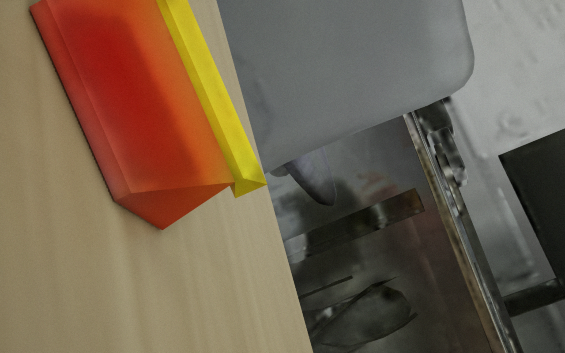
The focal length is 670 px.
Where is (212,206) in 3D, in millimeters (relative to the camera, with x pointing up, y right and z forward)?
(-13, -30, 286)

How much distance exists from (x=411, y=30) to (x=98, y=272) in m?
0.847

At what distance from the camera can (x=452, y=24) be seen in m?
0.971

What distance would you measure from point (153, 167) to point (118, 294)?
0.042 m

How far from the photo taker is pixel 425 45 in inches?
38.63

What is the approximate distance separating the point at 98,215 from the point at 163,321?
0.127ft

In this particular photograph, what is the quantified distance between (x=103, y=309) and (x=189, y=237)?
0.247 feet

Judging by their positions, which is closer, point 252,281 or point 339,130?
point 252,281

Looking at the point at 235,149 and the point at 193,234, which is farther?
the point at 193,234

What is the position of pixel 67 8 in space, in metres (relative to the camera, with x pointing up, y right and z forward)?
(0.051, -0.065, 0.203)

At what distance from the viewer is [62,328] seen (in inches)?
6.14

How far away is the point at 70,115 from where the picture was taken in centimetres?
20.1

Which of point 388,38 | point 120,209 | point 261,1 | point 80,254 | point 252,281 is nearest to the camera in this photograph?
point 80,254

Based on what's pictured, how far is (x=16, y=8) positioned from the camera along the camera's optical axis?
19.6 cm

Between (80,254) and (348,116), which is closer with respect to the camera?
(80,254)

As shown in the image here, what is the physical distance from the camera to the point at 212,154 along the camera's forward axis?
21.4 cm

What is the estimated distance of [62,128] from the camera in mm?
193

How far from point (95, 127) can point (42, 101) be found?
0.74 inches

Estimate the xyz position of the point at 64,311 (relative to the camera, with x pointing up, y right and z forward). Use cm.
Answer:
(-3.2, -5.2, 15.9)

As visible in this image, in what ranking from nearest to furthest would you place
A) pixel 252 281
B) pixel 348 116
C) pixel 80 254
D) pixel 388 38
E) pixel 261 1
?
pixel 80 254, pixel 252 281, pixel 261 1, pixel 388 38, pixel 348 116

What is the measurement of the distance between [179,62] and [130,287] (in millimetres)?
72

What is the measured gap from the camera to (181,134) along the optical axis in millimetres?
211

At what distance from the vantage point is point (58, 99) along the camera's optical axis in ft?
0.648
